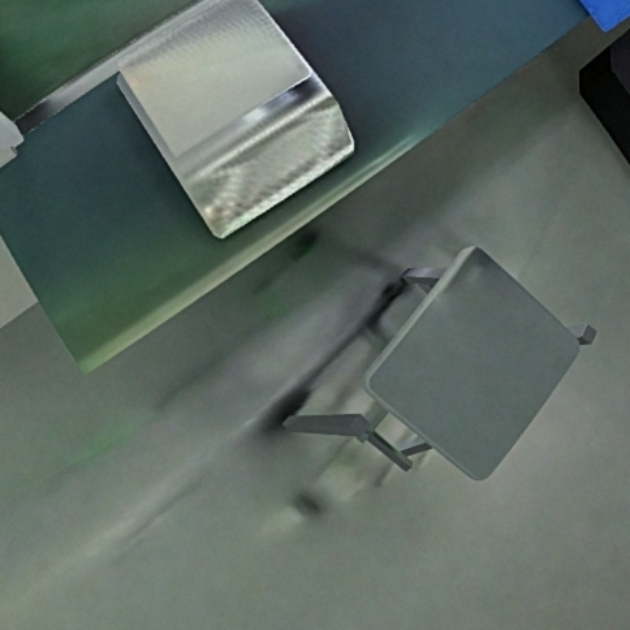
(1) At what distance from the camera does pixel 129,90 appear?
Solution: Approximately 82 cm
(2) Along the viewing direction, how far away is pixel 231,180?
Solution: Approximately 83 cm
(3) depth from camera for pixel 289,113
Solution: Approximately 84 cm
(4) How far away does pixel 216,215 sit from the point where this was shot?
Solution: Approximately 85 cm
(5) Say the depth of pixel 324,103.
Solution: Approximately 84 cm
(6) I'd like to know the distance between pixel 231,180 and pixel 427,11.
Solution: Approximately 51 cm
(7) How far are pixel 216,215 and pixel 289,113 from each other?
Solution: Approximately 19 cm
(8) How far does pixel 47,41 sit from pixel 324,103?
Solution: Approximately 53 cm
